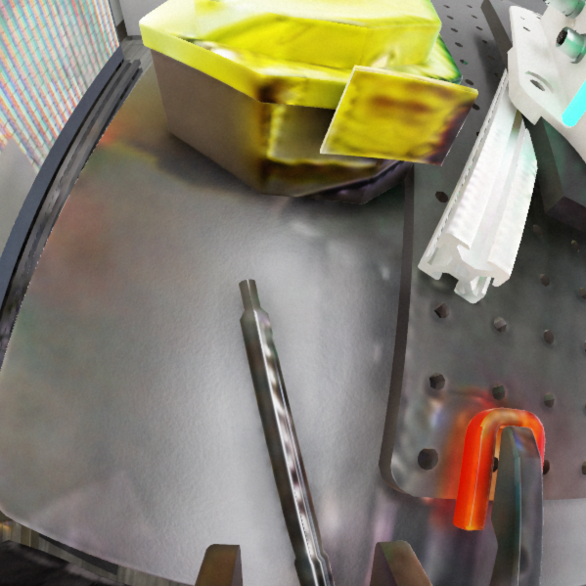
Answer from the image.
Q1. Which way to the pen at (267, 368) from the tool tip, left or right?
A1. left

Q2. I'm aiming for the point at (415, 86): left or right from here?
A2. right

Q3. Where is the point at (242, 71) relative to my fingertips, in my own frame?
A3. left: 0.7 inches, up: 4.9 inches, forward: 1.0 inches

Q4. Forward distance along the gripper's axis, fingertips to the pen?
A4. 2.0 inches

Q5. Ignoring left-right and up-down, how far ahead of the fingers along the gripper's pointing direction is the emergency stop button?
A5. 0.9 inches

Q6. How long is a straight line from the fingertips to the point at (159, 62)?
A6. 6.6 inches

